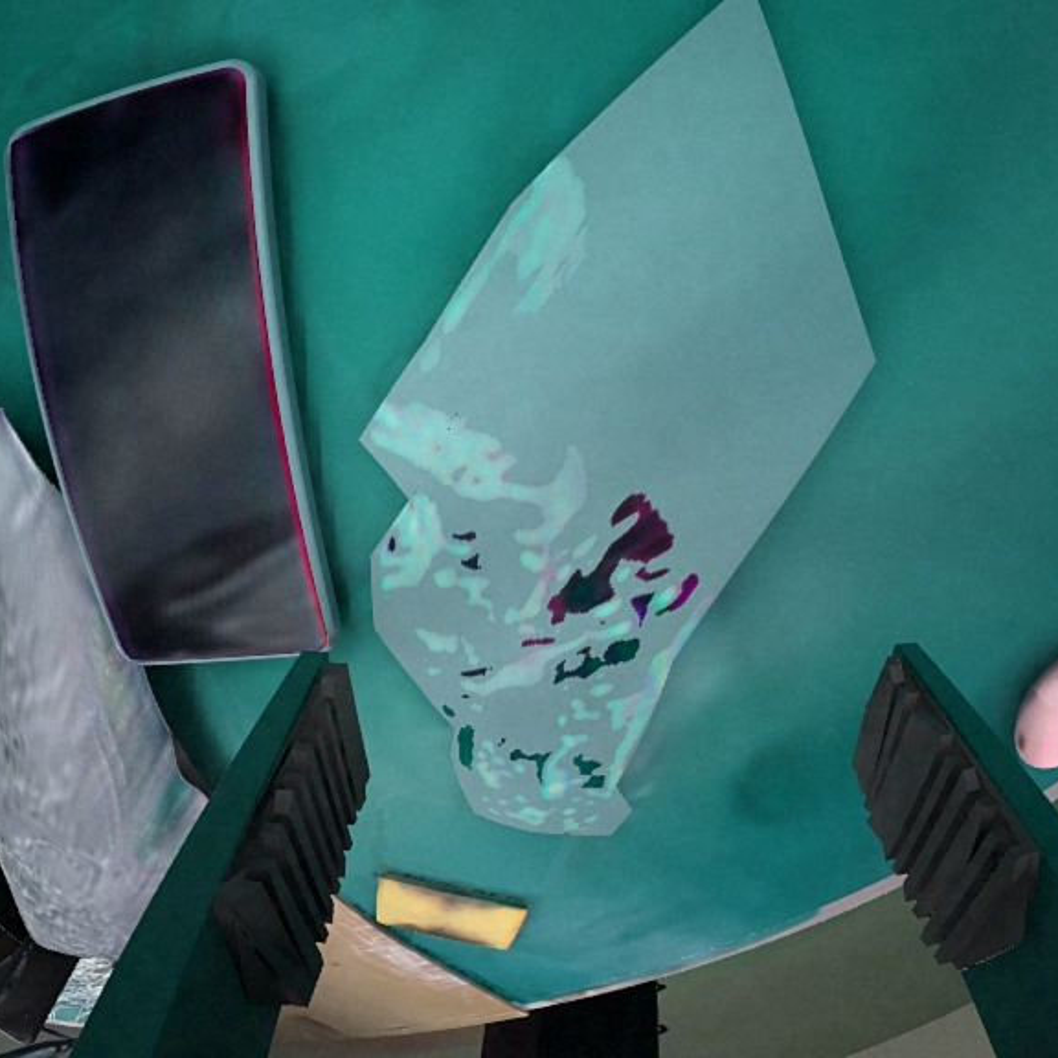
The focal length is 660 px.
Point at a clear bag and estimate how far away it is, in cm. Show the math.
Pixel: (610, 436)
Edges: (442, 312), (785, 499)
Apparent span = sqrt((785 - 442)**2 + (499 - 312)**2) = 391 px
Real span ~ 9.4 cm
Distance = focal length * real span / apparent span = 660 * 9.4 / 391 = 15.9 cm
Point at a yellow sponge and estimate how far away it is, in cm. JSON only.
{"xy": [454, 910], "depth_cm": 24.7}
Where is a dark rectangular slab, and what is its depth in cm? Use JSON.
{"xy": [232, 581], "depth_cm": 16.8}
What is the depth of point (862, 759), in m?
0.10
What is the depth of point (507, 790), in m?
0.21
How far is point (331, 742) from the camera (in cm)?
8.1
